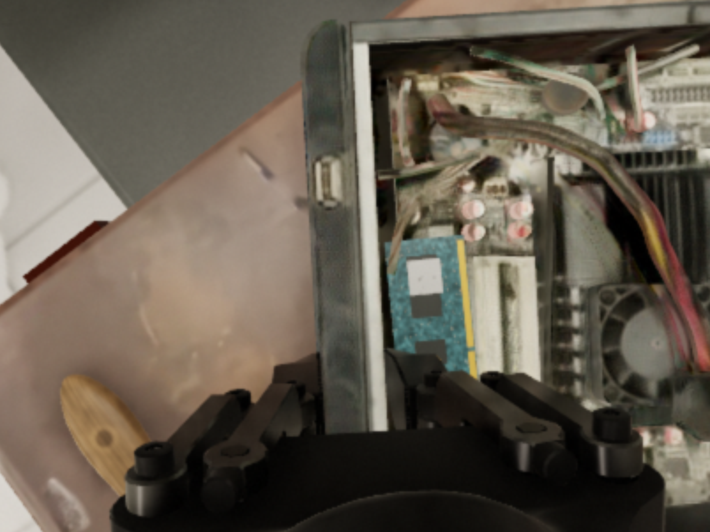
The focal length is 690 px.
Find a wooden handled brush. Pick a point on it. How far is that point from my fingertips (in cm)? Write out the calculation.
Where the fingertips would meet: at (350, 359), depth: about 23.2 cm
Wooden handled brush: at (103, 412), depth: about 26.8 cm
Ahead = object depth - fingertip depth = 26.8 - 23.2 = 3.6 cm
Right of the fingertips: about -9.6 cm
Down from the fingertips: about 2.7 cm
Total distance = sqrt(ahead^2 + right^2 + down^2) = sqrt(3.6^2 + (-9.6)^2 + 2.7^2) = 10.6 cm
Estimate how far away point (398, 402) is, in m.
0.186
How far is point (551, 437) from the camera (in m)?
0.118
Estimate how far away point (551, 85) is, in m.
0.256
